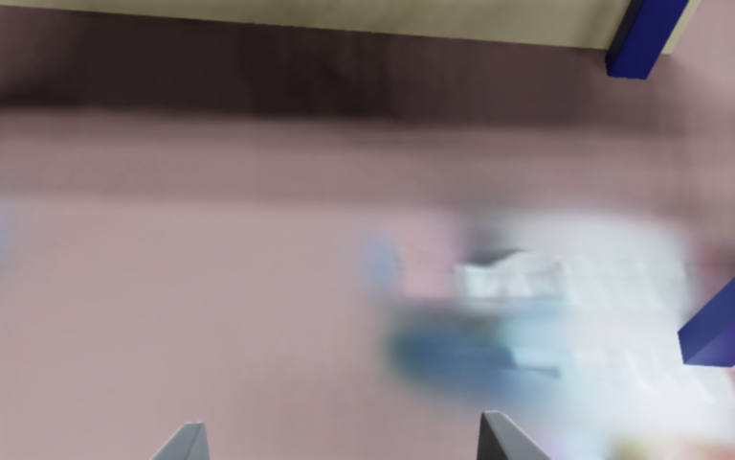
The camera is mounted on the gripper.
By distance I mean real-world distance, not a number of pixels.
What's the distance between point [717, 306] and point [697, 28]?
0.544 metres.
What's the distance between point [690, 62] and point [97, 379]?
0.915 metres.
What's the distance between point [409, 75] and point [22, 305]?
0.580 metres.
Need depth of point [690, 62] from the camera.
1.074 metres.
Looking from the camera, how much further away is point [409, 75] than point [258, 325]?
0.210 metres.
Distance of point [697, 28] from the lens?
1.114 metres.
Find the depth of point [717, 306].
0.758 metres.
